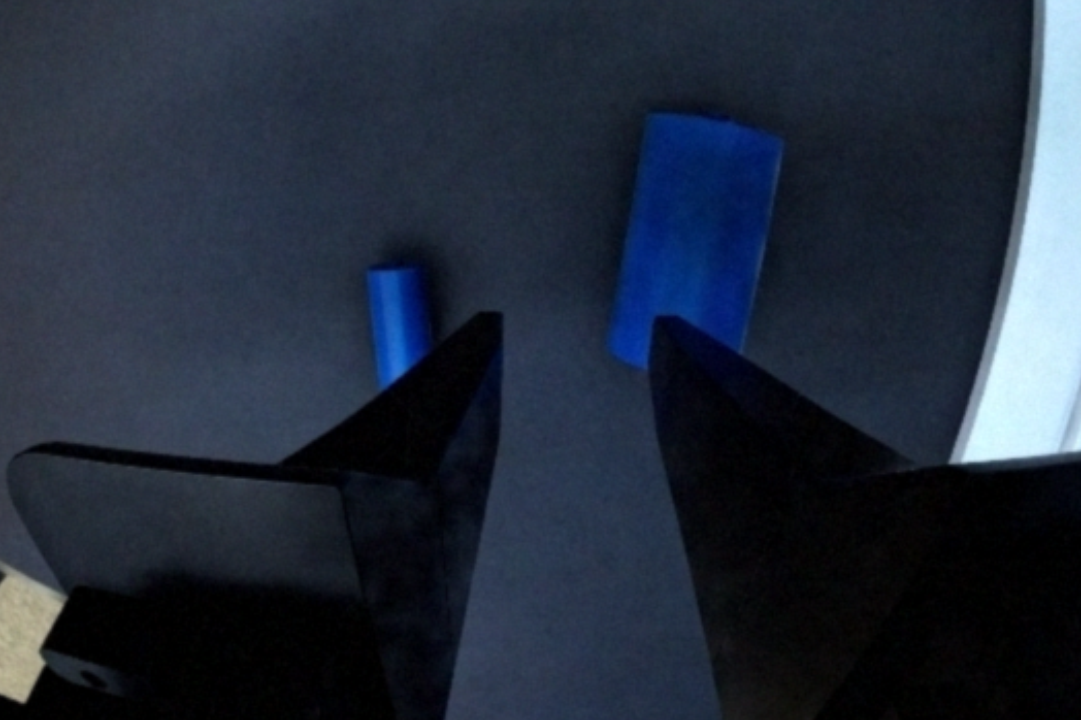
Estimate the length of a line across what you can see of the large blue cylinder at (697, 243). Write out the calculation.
Actual size ≈ 3.2 cm
Edges: (627, 231), (762, 255)
Size in pixels = √((762 - 627)² + (255 - 231)²) = 137 px
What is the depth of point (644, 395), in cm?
17.8
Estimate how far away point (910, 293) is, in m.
0.168
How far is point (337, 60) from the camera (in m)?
0.158
